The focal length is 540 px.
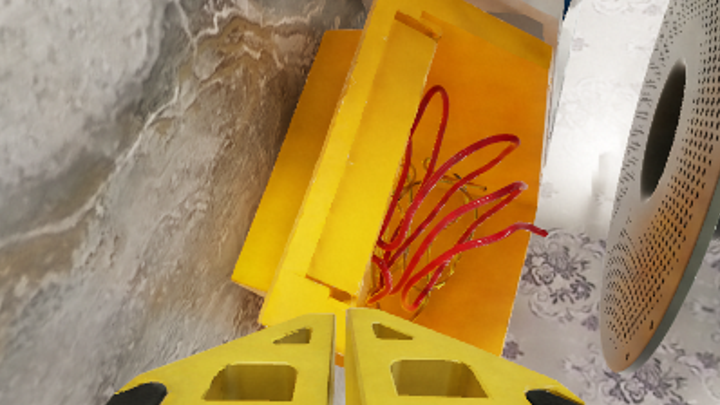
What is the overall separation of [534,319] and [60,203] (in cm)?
33.7

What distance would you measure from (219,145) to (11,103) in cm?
6.5

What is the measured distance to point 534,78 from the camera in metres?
0.195

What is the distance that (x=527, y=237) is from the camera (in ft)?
0.987

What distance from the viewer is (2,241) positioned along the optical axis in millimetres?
97

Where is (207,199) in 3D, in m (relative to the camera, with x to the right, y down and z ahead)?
(-0.044, -0.001, 0.154)

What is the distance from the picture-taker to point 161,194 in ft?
0.444

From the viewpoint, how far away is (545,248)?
39.1 cm

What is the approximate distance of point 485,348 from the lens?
285mm

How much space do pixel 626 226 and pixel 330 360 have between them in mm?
232

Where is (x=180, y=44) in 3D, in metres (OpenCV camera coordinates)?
(-0.045, -0.039, 0.131)

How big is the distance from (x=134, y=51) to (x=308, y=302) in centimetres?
7.6

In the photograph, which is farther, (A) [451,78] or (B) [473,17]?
(A) [451,78]

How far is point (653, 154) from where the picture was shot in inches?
10.18

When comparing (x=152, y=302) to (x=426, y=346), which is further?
(x=152, y=302)

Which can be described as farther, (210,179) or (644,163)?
(644,163)

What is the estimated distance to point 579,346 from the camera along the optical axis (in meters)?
0.370

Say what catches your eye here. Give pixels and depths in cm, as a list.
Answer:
- red cable (378, 295): 21.5 cm
